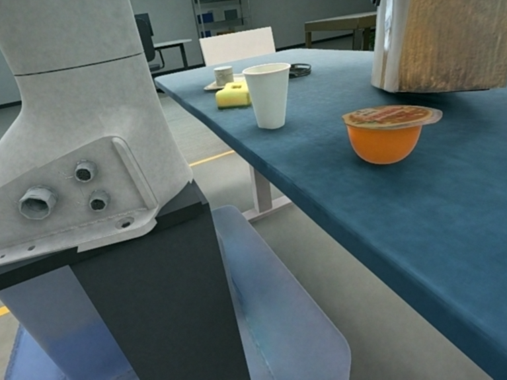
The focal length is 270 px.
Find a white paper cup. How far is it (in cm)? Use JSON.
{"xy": [264, 91], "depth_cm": 40.5}
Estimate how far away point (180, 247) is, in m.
0.297
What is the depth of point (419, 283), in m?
0.175
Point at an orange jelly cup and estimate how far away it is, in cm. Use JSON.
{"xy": [373, 132], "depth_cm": 27.0}
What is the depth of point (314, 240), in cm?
123.1
